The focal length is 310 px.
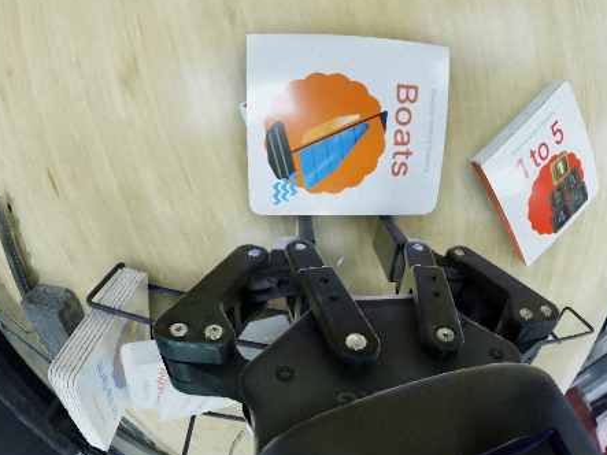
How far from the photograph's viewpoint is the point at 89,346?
0.399 ft

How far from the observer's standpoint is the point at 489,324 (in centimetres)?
10.9

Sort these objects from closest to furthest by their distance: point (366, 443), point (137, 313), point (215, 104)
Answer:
point (366, 443), point (215, 104), point (137, 313)

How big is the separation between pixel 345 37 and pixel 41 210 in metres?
0.233

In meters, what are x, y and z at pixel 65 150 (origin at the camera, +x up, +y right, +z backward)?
(0.045, -0.153, -0.152)

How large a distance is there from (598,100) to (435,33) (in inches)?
6.12

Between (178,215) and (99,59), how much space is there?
0.106 metres

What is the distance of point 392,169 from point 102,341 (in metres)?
0.173

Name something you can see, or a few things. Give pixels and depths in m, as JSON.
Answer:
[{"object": "white book", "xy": [304, 93], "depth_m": 0.132}]

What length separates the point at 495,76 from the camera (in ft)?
0.462

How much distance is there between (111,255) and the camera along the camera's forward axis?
187mm

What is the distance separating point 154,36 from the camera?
12.7cm

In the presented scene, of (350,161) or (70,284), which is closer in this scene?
(350,161)

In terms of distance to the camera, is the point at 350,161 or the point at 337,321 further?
the point at 350,161

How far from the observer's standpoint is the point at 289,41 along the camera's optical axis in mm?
122

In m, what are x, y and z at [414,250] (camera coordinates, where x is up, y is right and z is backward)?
(-0.010, 0.047, -0.125)

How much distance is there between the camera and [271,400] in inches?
2.50

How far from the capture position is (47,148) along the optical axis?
15.1 centimetres
